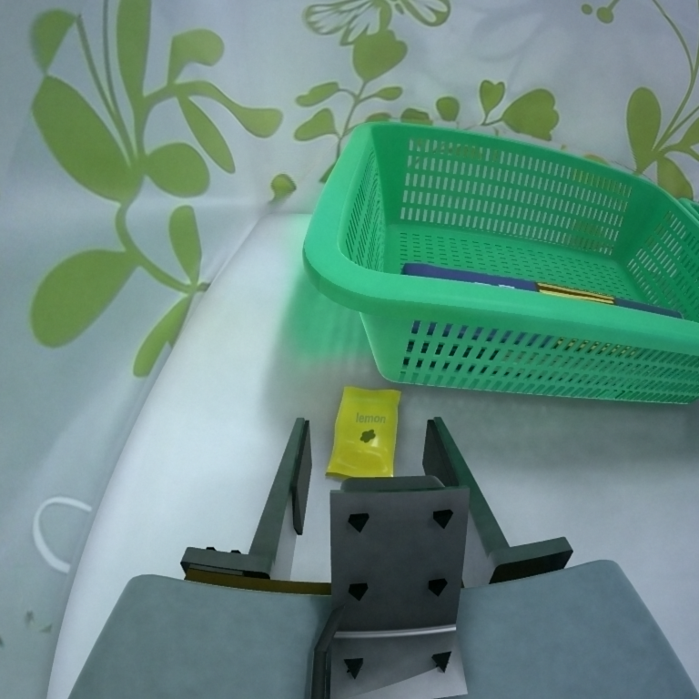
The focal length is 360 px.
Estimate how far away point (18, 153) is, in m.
0.093
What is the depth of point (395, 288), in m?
0.130
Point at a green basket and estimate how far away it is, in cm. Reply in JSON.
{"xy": [362, 187], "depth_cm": 22.5}
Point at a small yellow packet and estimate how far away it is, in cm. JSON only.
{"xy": [353, 447], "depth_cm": 19.0}
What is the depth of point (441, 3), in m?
0.203
